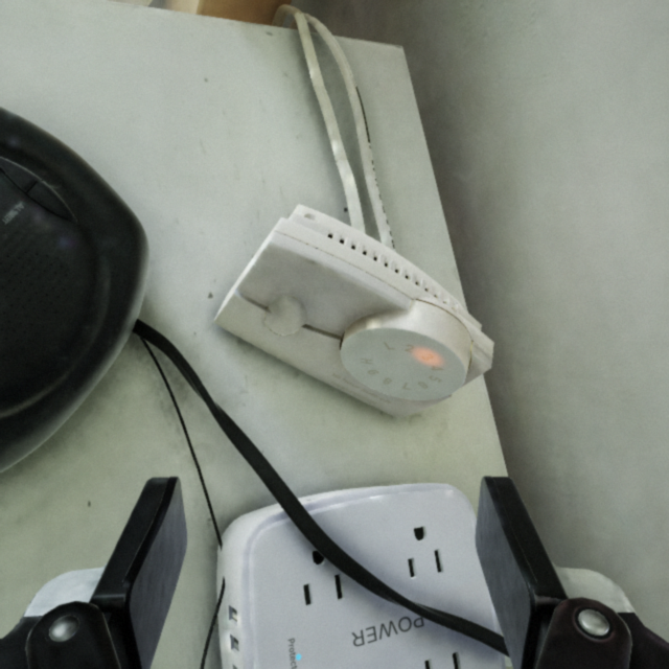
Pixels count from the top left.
please estimate depth for the black power cable at 356,574
(in cm) Answer: That's 21.0cm.
Quick one: depth of pixel 440,434 in cm? Answer: About 29.9cm from the camera.
Would you say pixel 202,278 sits under 17cm away from the camera? Answer: no
Tell me how far into the scene pixel 452,532 sits, measured from the camera. (in cm) Answer: Pixel 452,532 sits about 24.0cm away.
closer one? pixel 489,266 / pixel 283,346 Answer: Pixel 283,346 is nearer the lens.
Give me the direct distance from pixel 336,386 to the black power cable at 356,574. (in cm) Answer: Roughly 9.2cm in a straight line.
What's the distance from my viewpoint to pixel 372,350 in cm? Answer: That's 23.4cm.
